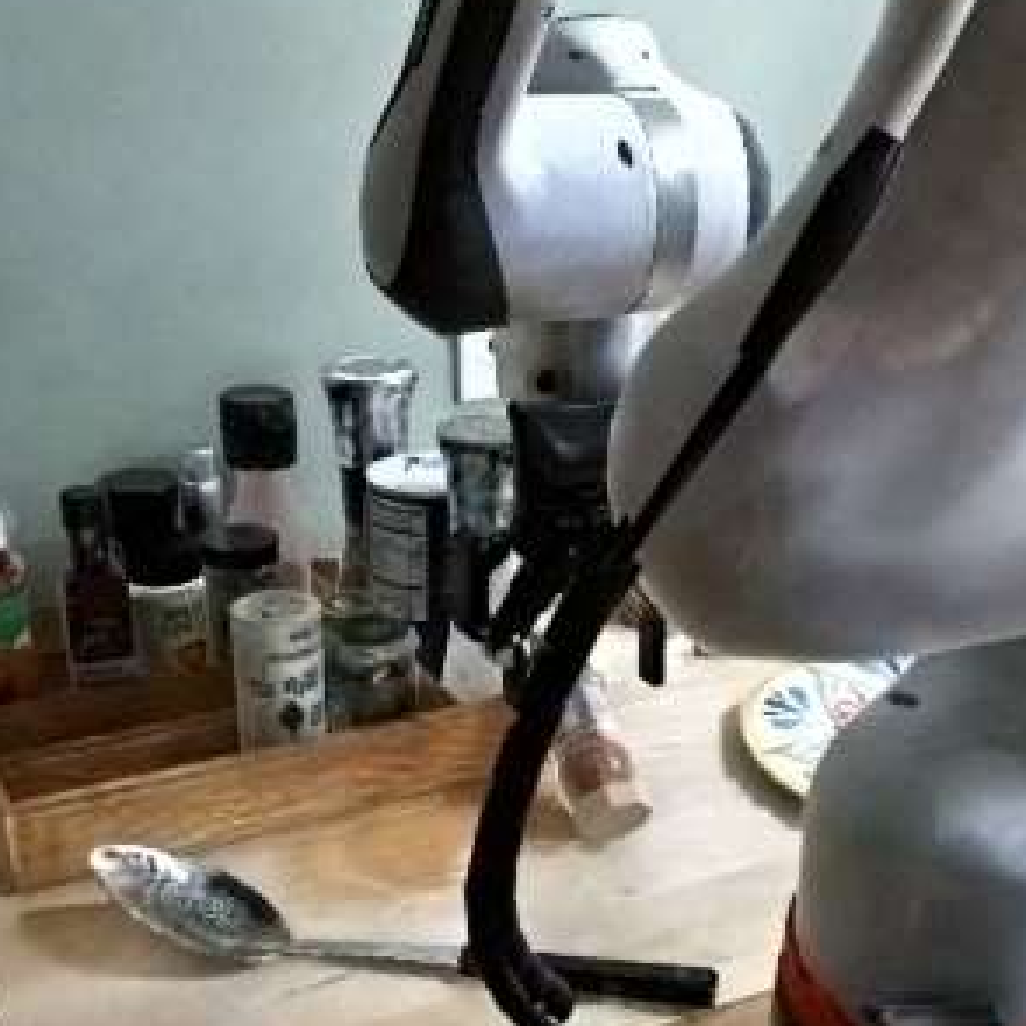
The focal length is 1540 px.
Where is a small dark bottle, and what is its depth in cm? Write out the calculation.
Location: (102, 640)
Edges: (86, 530), (105, 683)
Size in the image = √((105 − 86)² + (683 − 530)²) = 154 px
Actual size ≈ 9.5 cm
Distance from the camera = focal length × actual size / size in the image = 1540 × 9.5 / 154 = 95.0 cm
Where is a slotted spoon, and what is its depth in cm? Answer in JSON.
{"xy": [109, 867], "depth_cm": 77.0}
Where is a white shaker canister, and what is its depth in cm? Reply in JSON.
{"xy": [266, 703], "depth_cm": 86.1}
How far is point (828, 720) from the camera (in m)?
0.998
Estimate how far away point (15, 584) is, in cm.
89.6
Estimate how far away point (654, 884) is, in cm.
83.7
